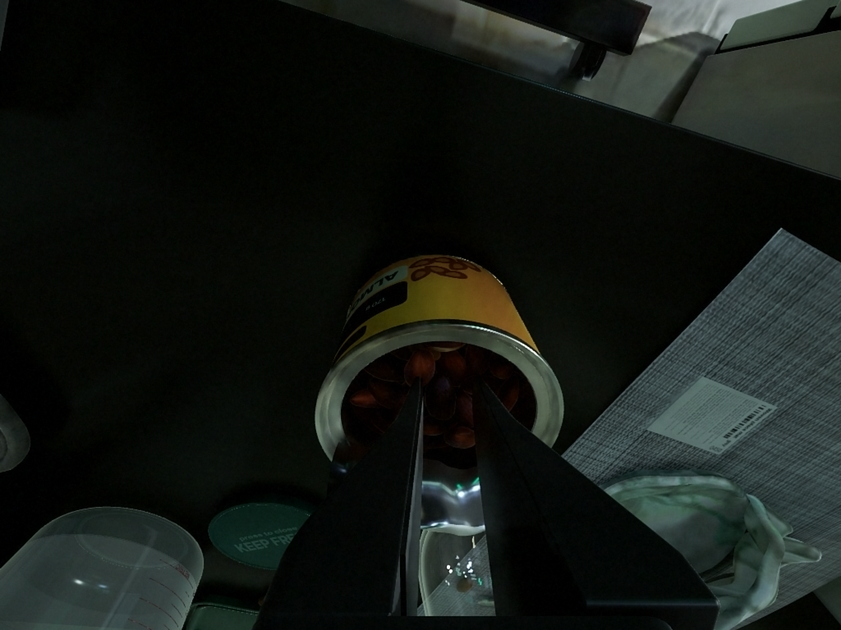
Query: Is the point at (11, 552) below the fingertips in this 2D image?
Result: Yes.
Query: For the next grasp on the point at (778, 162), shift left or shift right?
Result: Right for the point at (778, 162).
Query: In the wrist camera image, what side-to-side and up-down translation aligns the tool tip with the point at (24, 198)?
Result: Roughly 16.9 cm to the left and 6.9 cm up.
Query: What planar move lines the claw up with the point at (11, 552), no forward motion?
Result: Shift it 31.9 cm to the left and 18.3 cm down.
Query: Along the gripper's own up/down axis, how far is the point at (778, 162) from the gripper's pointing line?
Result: About 8.3 cm up.
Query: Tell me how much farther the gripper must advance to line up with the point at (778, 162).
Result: 3.7 cm forward.
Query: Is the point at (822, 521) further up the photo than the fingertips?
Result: No.
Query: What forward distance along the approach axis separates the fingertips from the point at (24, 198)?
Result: 3.3 cm in the pointing direction.
